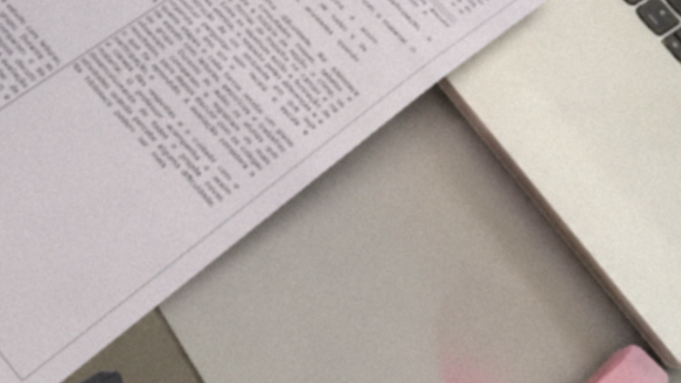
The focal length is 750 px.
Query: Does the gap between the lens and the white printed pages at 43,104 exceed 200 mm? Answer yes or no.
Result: yes
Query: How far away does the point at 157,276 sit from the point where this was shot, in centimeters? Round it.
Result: 30
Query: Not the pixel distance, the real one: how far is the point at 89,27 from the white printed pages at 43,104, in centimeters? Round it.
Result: 4
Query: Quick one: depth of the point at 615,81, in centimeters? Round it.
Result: 36
